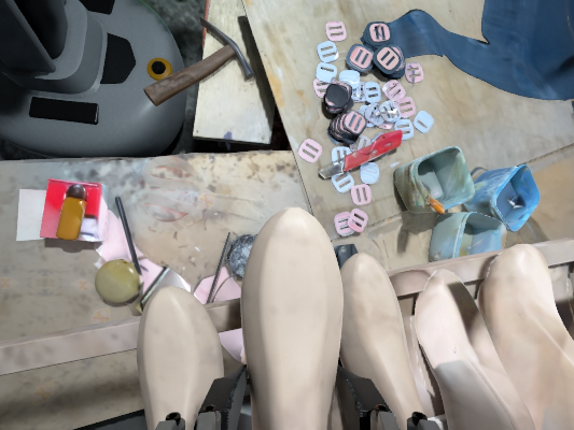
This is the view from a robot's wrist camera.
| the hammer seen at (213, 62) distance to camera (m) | 0.542 |
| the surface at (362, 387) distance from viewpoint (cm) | 12.4 |
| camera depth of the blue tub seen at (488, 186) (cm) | 51.9 |
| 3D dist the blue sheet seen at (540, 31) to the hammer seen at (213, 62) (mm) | 762 |
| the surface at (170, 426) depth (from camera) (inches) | 3.3 |
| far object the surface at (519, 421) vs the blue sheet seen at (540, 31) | blue sheet seen at (540, 31) |
